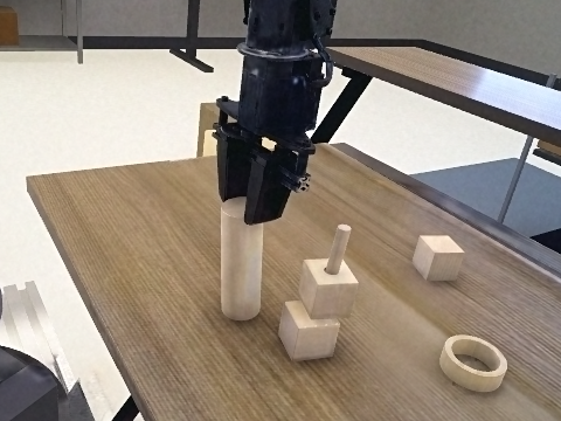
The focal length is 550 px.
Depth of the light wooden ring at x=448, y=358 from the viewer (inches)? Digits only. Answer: 15.3
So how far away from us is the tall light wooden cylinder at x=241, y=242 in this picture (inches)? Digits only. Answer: 14.7
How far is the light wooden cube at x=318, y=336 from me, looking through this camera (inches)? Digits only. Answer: 14.8
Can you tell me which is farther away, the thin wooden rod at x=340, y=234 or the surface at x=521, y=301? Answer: surface at x=521, y=301
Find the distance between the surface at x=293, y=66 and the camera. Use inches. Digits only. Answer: 13.3
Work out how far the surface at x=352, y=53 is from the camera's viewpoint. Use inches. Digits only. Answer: 27.6
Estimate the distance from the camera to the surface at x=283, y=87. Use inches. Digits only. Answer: 13.2
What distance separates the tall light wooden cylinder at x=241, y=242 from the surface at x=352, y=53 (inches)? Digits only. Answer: 16.2
